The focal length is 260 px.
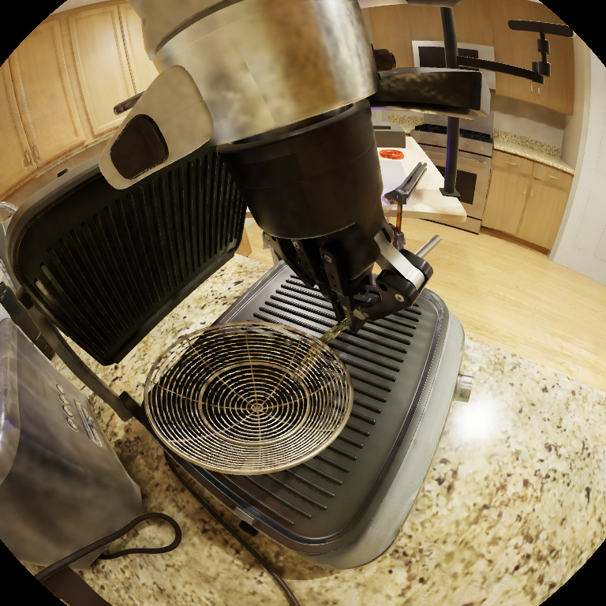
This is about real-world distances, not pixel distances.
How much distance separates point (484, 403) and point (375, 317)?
21.1 centimetres

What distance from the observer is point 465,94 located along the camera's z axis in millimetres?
85

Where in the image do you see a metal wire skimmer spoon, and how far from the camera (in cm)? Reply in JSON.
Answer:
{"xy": [340, 326], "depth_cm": 22.3}

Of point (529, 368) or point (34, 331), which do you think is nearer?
point (529, 368)

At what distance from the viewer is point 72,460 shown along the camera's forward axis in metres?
0.140

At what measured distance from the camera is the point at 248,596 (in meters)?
0.133

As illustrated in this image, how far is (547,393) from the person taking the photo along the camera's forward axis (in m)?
0.225

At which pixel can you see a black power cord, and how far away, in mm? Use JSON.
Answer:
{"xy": [163, 516], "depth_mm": 178}

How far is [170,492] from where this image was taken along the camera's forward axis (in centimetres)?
21.8

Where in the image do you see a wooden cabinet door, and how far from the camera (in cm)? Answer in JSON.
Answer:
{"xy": [57, 132], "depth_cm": 81.7}

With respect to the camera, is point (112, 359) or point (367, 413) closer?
point (367, 413)

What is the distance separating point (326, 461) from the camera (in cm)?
16.6

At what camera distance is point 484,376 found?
0.884 feet

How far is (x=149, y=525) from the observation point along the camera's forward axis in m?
0.184

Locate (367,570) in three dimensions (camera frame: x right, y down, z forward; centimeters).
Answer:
(5.8, 24.1, 14.6)

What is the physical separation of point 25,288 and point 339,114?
21.6 centimetres

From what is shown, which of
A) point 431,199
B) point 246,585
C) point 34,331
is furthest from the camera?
point 431,199

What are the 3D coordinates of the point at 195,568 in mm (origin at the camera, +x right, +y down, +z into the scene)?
(-108, 266, 152)

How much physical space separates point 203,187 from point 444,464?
0.379 metres

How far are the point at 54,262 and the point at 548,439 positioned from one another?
50.9cm
